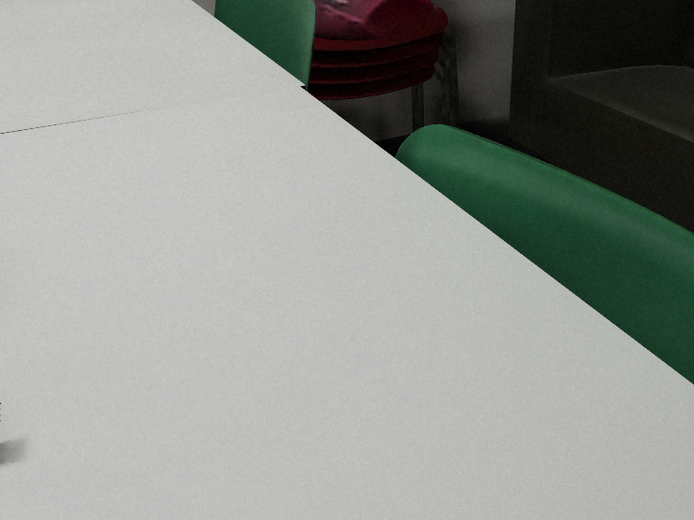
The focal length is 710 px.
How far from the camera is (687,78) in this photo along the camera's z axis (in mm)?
1822

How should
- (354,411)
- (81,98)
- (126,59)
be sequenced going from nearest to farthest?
(354,411)
(81,98)
(126,59)

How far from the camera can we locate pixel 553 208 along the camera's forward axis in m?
0.515

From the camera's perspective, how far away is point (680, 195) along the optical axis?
5.108 feet

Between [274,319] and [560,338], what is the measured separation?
0.542 ft

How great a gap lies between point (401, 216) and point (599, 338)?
19.0 centimetres

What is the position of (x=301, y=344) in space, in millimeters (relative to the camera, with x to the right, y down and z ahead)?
(-24, 47, 398)

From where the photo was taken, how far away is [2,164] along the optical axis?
660 mm

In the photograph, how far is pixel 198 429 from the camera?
34.7 cm

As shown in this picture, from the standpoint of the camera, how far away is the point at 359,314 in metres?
0.419

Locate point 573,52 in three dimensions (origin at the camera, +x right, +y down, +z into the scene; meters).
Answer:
(0.640, -0.585, 1.929)

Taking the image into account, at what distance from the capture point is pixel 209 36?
105.6cm

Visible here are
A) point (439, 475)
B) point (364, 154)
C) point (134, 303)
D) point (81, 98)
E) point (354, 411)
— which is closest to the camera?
point (439, 475)

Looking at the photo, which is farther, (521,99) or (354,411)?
(521,99)

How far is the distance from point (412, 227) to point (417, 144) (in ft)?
0.444

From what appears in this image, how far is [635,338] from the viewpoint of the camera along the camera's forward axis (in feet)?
1.498

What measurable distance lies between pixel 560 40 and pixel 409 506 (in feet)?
6.031

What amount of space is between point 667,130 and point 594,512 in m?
1.476

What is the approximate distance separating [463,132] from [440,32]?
1366 millimetres

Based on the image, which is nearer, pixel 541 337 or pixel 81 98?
pixel 541 337

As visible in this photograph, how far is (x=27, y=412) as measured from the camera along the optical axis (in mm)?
369

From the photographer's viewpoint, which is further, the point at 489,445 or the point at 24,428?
the point at 24,428

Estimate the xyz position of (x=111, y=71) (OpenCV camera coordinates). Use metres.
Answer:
(-0.287, -0.233, 0.914)
